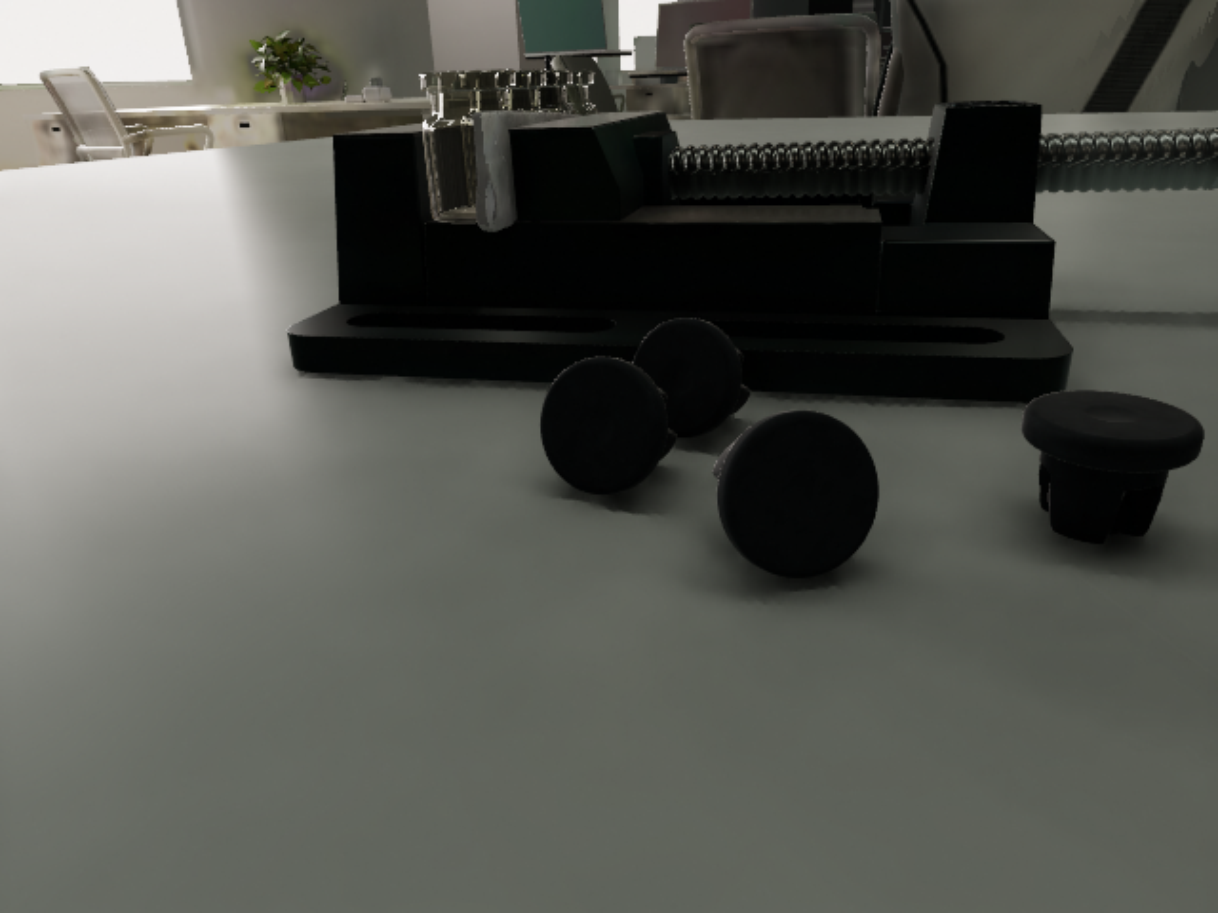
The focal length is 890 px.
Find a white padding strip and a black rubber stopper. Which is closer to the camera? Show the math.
White padding strip: pixel (486, 141), depth ≈ 17.0 cm
Black rubber stopper: pixel (798, 527), depth ≈ 9.8 cm
Depths: 9.8 < 17.0
Closer: black rubber stopper
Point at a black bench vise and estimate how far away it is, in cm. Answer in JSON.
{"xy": [929, 305], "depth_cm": 17.3}
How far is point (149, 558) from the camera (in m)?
0.112
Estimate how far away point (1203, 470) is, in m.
0.125
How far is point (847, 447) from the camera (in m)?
0.099
